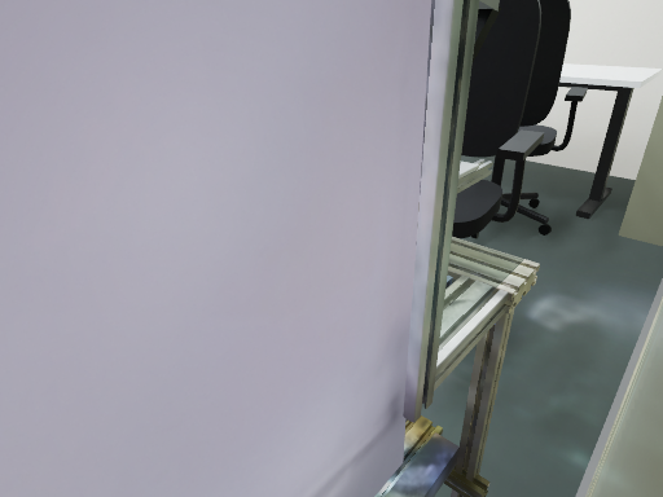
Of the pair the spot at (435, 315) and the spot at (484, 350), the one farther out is the spot at (484, 350).
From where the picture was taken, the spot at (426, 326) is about 0.317 m away.
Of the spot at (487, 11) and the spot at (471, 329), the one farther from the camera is the spot at (487, 11).
